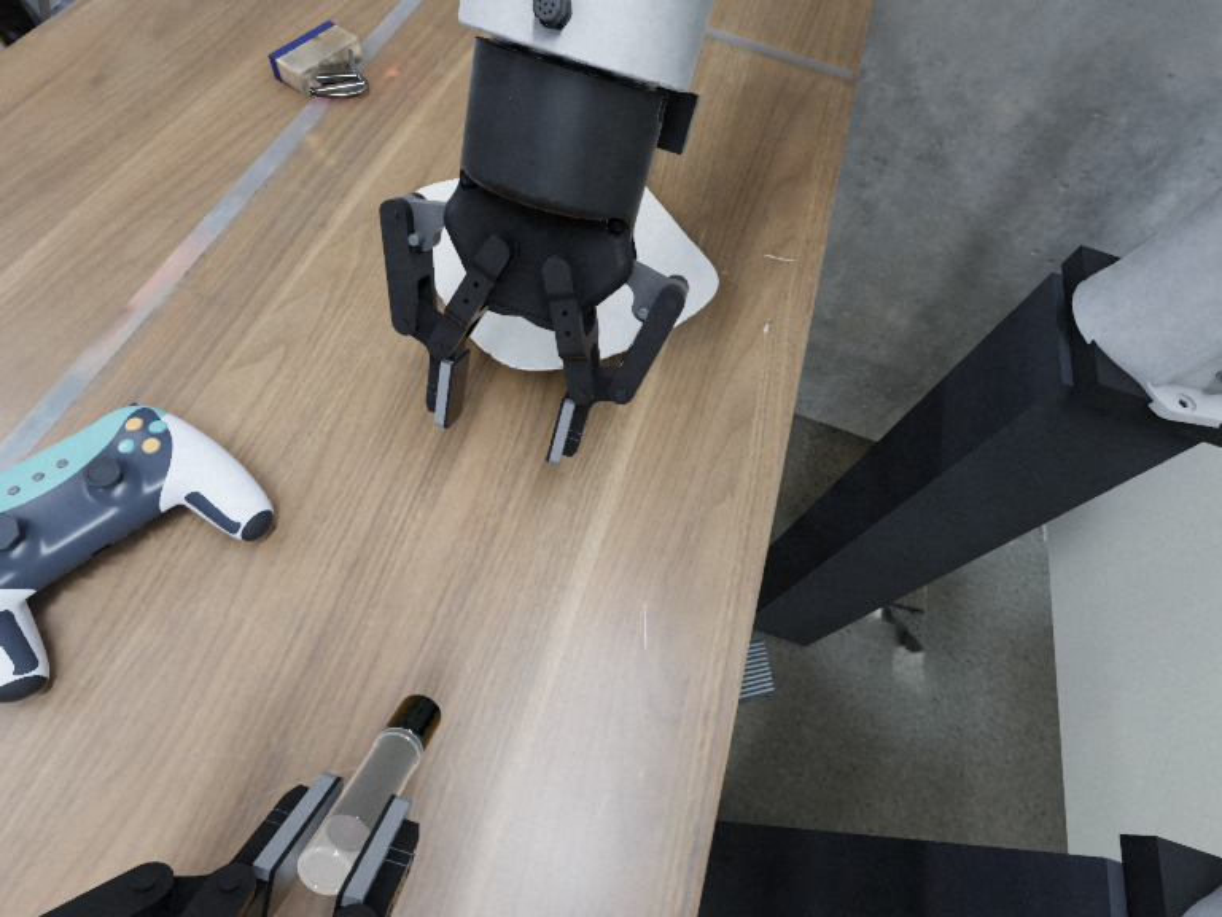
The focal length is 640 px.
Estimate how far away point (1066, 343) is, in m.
0.572
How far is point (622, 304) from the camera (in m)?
0.505
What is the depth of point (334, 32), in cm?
59.5
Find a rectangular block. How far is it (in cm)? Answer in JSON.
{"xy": [326, 56], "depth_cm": 57.6}
